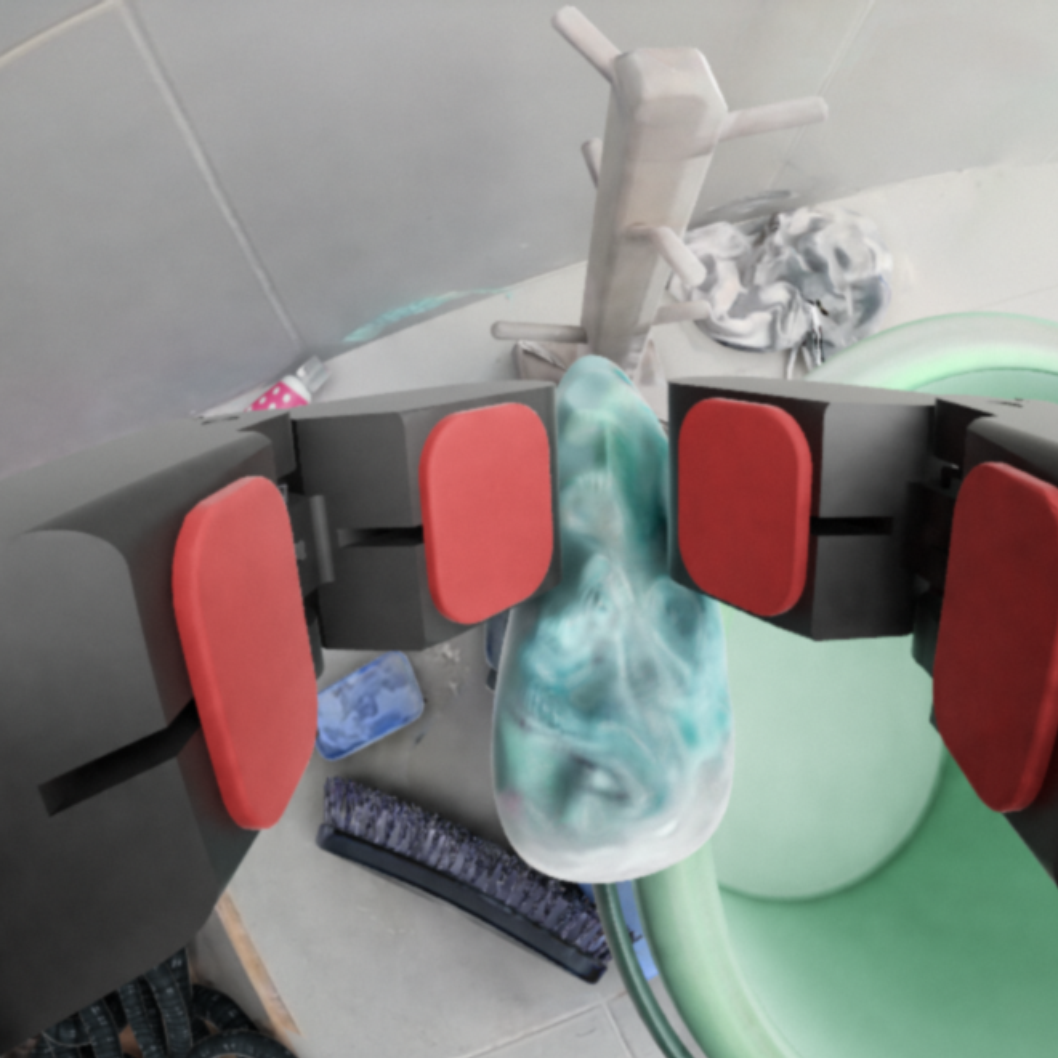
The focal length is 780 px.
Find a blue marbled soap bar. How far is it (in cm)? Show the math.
Position in the image: (356, 702)
Opposite edges: (346, 675), (381, 738)
Size in pixels = √((381 - 346)² + (738 - 675)²) = 72 px
Physical size ≈ 4.3 cm
Distance = focal length × physical size / size in pixels = 780 × 4.3 / 72 = 46.6 cm
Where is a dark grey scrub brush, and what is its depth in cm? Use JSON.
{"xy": [391, 847], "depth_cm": 42.5}
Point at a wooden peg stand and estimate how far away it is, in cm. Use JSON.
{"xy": [658, 140], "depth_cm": 20.5}
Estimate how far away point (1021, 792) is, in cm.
6.7
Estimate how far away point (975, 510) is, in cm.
7.7
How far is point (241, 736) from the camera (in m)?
0.069
